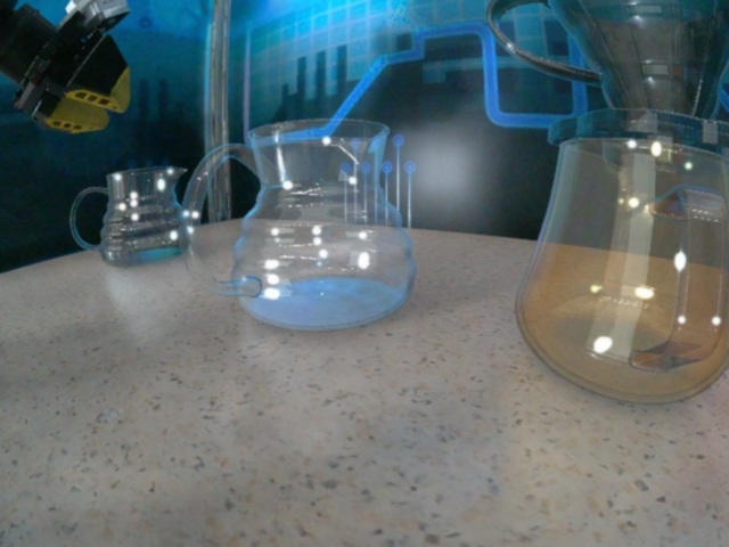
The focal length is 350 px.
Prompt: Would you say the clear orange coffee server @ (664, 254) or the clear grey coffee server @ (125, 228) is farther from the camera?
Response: the clear grey coffee server

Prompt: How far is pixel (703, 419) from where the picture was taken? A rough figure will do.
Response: 3 in

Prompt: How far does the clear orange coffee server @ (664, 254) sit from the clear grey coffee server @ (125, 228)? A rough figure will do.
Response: 15 in

